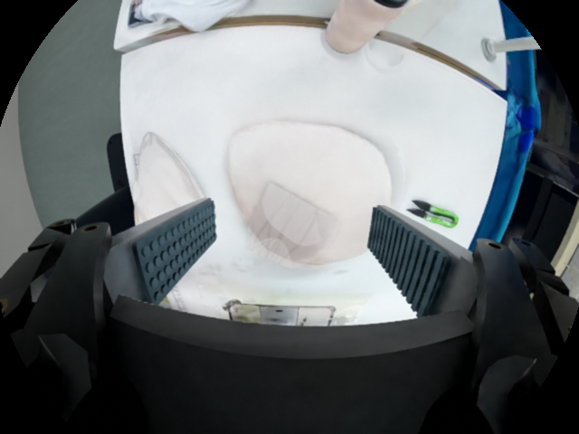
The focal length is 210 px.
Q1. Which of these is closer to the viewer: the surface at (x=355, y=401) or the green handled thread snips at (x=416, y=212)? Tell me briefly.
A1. The surface at (x=355, y=401), by the look of it.

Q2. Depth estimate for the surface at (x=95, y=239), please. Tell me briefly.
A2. About 0.030 metres from the camera.

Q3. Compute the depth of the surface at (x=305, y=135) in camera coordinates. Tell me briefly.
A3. 0.194 metres.

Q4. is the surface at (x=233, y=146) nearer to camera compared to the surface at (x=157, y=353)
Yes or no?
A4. no

